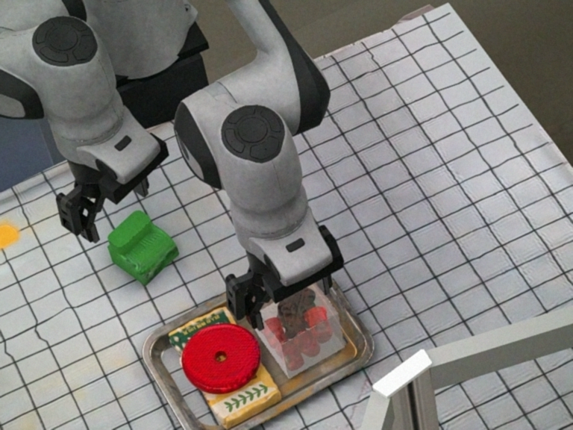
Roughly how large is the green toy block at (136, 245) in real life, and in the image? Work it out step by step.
Physical size ≈ 8.0 cm
Endpoints: (117, 226), (161, 270)
Size in pixels = √((161 - 117)² + (270 - 226)²) = 62 px
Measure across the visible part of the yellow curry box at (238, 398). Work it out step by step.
Physical size ≈ 8.3 cm
Endpoints: (212, 411), (273, 381)
Size in pixels = √((273 - 212)² + (411 - 381)²) = 68 px
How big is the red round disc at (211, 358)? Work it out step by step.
Physical size ≈ 9.8 cm
Endpoints: (181, 358), (260, 358)
Size in pixels = 260 - 181 = 79 px
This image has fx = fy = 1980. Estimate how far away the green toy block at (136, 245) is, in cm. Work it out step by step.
Depth = focal length × physical size / size in pixels = 1980 × 8.0 / 62 = 255.5 cm
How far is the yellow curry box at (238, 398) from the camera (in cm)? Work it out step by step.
Depth = focal length × physical size / size in pixels = 1980 × 8.3 / 68 = 241.7 cm
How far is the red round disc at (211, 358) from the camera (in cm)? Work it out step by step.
Depth = focal length × physical size / size in pixels = 1980 × 9.8 / 79 = 245.6 cm
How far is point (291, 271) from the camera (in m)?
2.204
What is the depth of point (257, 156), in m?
2.122
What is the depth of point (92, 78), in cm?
219.7
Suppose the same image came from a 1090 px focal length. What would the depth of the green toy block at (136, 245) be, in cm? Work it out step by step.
Depth = focal length × physical size / size in pixels = 1090 × 8.0 / 62 = 140.6 cm
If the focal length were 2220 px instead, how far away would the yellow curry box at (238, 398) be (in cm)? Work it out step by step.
Depth = focal length × physical size / size in pixels = 2220 × 8.3 / 68 = 271.0 cm
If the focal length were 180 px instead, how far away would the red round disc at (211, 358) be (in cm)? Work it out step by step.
Depth = focal length × physical size / size in pixels = 180 × 9.8 / 79 = 22.3 cm
